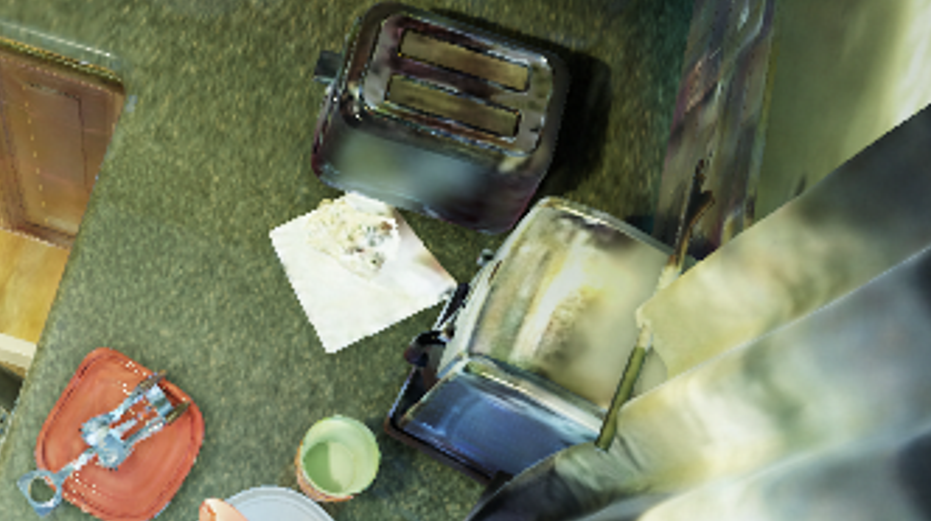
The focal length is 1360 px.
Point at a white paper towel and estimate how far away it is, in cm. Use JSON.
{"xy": [368, 239], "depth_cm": 151.4}
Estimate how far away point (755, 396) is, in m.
0.925
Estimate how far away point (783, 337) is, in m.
0.876
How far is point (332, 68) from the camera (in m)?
1.484
